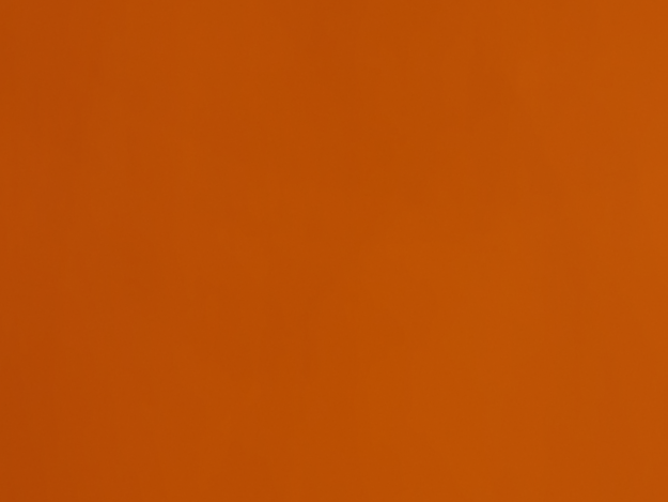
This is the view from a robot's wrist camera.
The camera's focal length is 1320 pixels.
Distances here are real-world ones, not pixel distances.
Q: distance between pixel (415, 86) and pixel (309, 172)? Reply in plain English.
About 3 mm apart.

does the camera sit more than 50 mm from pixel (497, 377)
no

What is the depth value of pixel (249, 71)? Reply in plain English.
Approximately 31 mm.

